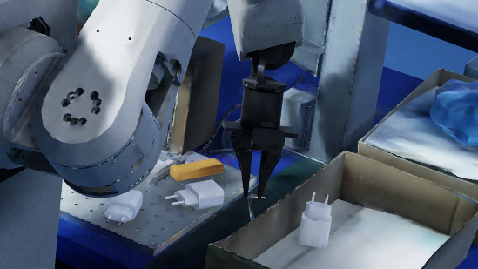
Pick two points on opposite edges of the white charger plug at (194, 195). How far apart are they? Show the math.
Physical size: about 6.7 cm
Edges: (176, 199), (223, 191)
Size in pixels = sqrt((223 - 176)^2 + (199 - 191)^2) = 48 px
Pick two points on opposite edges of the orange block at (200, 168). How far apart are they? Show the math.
Physical size: about 8.3 cm
Edges: (169, 174), (223, 164)
Size in pixels = sqrt((223 - 169)^2 + (174 - 164)^2) = 55 px
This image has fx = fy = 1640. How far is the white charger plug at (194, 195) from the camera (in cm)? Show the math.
Depth = focal length * physical size / size in pixels = 1640 * 6.7 / 48 = 228.9 cm
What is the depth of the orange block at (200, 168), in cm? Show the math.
Depth = focal length * physical size / size in pixels = 1640 * 8.3 / 55 = 247.5 cm
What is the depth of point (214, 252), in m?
2.090
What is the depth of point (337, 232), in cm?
231.9
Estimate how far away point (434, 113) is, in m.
2.507
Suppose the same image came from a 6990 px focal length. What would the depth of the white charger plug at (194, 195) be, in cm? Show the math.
Depth = focal length * physical size / size in pixels = 6990 * 6.7 / 48 = 975.7 cm
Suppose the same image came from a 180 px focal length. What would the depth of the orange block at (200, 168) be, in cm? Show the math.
Depth = focal length * physical size / size in pixels = 180 * 8.3 / 55 = 27.2 cm
